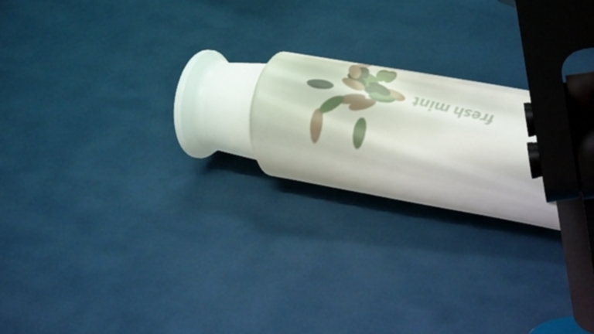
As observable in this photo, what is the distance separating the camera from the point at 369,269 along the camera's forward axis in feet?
1.731

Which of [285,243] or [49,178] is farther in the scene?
[49,178]

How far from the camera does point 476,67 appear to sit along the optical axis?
1.937ft

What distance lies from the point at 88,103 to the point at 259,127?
0.286 feet

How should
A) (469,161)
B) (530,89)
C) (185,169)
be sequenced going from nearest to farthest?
1. (530,89)
2. (469,161)
3. (185,169)

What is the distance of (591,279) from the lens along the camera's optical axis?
1.050 feet

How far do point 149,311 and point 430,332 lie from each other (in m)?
0.075

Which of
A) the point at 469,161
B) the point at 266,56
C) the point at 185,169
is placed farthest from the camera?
the point at 266,56

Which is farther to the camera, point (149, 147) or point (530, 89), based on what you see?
point (149, 147)

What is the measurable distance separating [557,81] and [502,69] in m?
0.320

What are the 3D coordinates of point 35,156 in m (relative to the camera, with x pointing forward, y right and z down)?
(0.596, -0.076, -0.003)

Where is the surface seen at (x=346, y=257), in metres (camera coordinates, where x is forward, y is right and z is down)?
(0.533, 0.013, 0.023)

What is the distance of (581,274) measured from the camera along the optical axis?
319 millimetres

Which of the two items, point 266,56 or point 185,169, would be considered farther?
point 266,56

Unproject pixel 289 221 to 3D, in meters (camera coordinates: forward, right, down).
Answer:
(0.550, -0.002, 0.015)

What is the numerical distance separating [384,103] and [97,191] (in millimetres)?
91

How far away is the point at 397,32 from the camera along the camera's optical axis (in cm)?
61.2

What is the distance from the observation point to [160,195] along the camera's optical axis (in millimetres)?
570

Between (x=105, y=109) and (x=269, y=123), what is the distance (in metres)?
0.083

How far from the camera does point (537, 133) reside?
0.273 meters

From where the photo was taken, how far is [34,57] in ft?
2.098

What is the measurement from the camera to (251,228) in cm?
55.0
